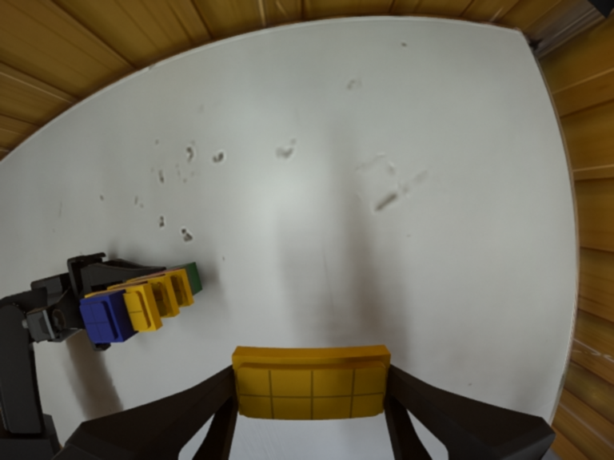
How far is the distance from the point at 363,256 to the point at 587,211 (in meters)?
0.433

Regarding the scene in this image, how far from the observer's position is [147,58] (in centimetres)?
26.1

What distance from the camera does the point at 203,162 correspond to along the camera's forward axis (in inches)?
10.77

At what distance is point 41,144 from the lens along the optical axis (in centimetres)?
27.5

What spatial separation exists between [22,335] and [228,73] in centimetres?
37.7

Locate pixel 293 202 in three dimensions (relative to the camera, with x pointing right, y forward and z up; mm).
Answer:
(-14, 274, 28)

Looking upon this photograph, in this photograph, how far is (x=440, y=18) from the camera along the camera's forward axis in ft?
0.849

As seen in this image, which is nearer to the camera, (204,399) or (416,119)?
(204,399)

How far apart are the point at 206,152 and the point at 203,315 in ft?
0.592

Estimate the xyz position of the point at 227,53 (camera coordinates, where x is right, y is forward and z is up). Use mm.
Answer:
(-94, 267, 209)

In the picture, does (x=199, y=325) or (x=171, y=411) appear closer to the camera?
(x=171, y=411)

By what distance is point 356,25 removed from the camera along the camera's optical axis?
26.2 centimetres

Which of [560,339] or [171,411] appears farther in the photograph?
[560,339]

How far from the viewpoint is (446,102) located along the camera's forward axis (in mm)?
266

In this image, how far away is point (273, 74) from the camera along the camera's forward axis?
0.878 ft

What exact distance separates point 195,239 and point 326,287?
14.9 cm

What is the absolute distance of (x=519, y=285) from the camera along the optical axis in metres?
0.275

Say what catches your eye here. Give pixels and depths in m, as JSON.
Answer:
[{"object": "yellow flat brick", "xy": [337, 393], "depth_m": 0.093}, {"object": "blue square brick", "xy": [100, 324], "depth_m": 0.131}]
